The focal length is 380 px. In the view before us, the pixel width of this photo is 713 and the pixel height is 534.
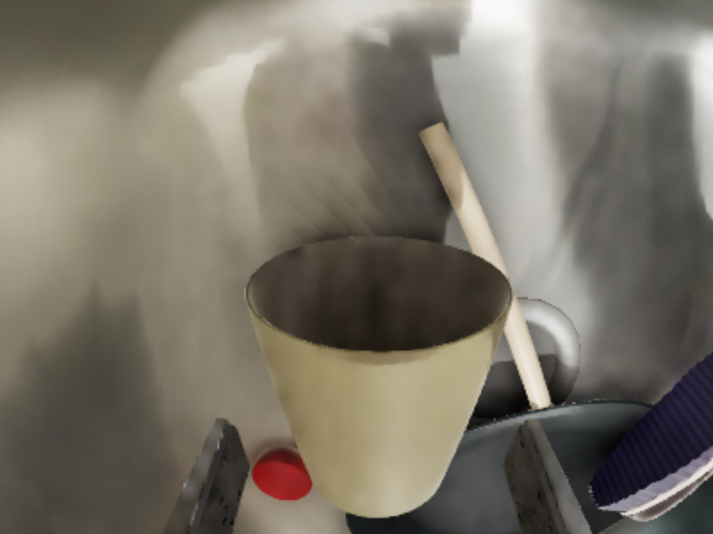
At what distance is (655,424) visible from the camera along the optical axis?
148 millimetres

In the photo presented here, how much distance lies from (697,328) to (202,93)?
293 mm

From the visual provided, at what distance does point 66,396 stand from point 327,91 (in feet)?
0.499

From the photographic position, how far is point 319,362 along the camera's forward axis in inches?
3.33

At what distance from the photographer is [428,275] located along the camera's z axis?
0.152m

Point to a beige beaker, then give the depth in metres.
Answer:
(375,346), 0.168 metres

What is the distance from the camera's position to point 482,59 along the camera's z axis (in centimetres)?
13.3

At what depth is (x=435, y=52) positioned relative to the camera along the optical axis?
0.134 m

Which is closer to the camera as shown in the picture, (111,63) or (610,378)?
(111,63)

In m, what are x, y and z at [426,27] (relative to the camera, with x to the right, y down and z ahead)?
(0.028, -0.096, 0.128)

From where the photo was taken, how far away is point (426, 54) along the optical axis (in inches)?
5.29

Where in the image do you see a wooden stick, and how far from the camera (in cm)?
[480,241], 14.7 cm

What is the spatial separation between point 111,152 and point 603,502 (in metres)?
0.286

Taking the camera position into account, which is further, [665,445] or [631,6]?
[665,445]

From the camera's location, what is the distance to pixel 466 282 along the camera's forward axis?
0.139 metres

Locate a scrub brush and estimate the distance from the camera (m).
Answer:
(708,433), 0.111 m

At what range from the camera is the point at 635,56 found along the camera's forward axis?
0.394 feet

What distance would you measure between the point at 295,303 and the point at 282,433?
88mm

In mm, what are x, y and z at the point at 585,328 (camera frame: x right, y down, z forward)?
(116, 33, 166)

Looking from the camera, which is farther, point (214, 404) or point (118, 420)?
point (214, 404)
